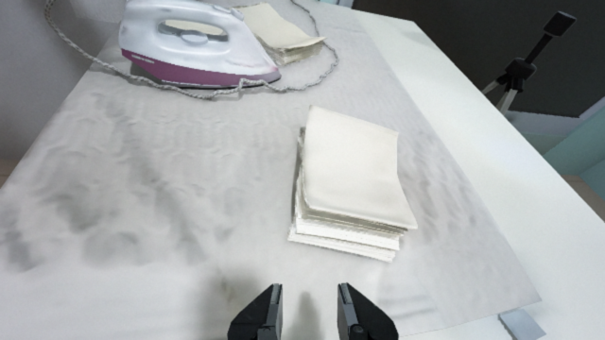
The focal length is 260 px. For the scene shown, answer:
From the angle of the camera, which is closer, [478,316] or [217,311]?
[217,311]

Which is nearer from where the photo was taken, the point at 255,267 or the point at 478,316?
the point at 255,267

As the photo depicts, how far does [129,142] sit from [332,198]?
26.6 centimetres

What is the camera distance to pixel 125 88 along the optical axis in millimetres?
388

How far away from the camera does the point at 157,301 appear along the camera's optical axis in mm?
223

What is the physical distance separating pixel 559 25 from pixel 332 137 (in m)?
0.72

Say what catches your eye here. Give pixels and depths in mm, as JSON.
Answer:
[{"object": "tripod", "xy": [561, 25], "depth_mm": 621}]

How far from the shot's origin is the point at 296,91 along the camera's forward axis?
0.48m

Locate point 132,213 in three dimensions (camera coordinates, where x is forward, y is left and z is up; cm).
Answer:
(26.3, 17.3, -4.5)

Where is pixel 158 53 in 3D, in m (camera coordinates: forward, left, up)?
(0.373, 0.208, 0.169)

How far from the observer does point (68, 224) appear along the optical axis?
24.4 centimetres

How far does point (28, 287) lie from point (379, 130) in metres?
0.39

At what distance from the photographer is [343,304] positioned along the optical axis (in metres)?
0.14

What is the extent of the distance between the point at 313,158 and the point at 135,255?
20.0cm

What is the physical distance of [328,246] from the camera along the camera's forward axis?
0.28m

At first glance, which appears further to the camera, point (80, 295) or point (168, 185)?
point (168, 185)

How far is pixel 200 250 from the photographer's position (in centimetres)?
25.5

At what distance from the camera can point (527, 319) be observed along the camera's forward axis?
28.9cm
